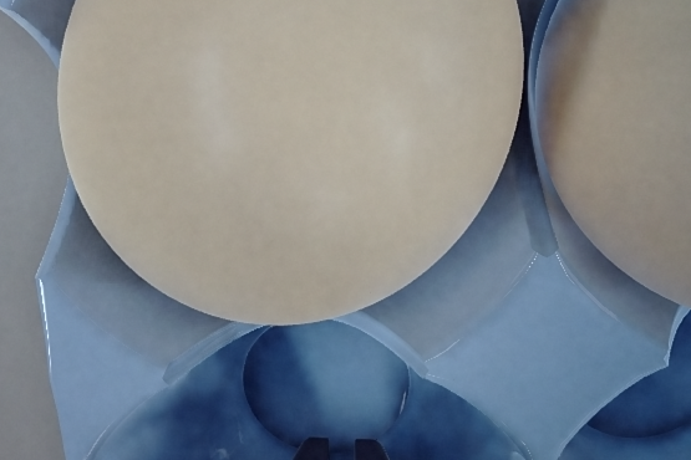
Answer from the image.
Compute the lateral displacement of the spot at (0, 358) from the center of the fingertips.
Left 2.0 inches.
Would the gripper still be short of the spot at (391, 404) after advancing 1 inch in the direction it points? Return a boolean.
False
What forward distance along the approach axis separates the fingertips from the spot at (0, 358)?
0.4 inches.
